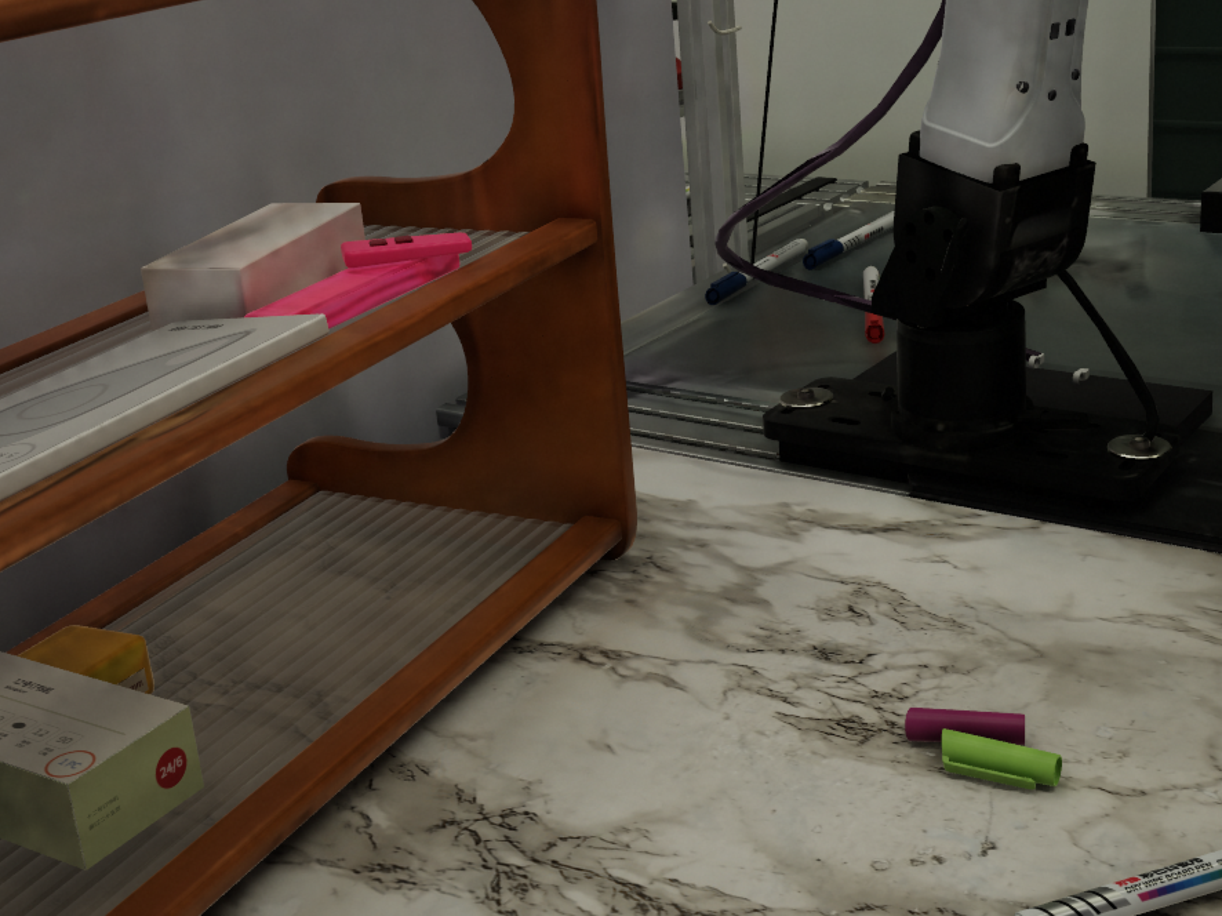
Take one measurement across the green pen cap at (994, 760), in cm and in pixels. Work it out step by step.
Actual size ≈ 4.1 cm
Endpoints: (942, 749), (1060, 775)
Size in the image = √((1060 − 942)² + (775 − 749)²) = 121 px
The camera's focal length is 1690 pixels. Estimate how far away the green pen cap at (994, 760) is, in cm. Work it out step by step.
Distance from the camera = focal length × actual size / size in the image = 1690 × 4.1 / 121 = 57.3 cm
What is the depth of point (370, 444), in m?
0.827
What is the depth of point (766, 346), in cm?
105.0
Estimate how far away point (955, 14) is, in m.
0.751
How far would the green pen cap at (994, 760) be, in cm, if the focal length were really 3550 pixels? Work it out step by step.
Distance from the camera = focal length × actual size / size in the image = 3550 × 4.1 / 121 = 120.3 cm
